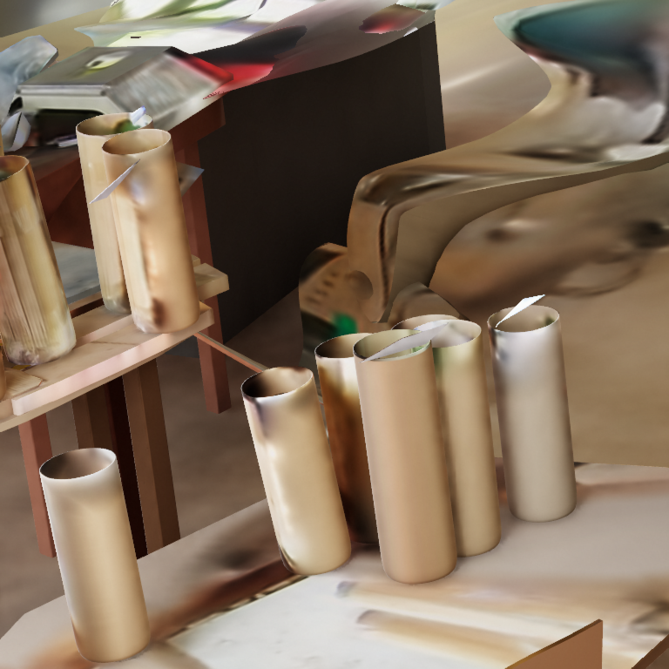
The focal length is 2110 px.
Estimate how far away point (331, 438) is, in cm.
340.4
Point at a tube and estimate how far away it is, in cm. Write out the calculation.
Pixel: (542, 368)
Edges: (497, 413), (568, 405)
Size in the image = √((568 − 497)² + (413 − 405)²) = 71 px
Real size ≈ 11.5 cm
Depth = focal length × real size / size in the image = 2110 × 11.5 / 71 = 341.8 cm
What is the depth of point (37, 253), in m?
3.372
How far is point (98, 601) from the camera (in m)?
3.111
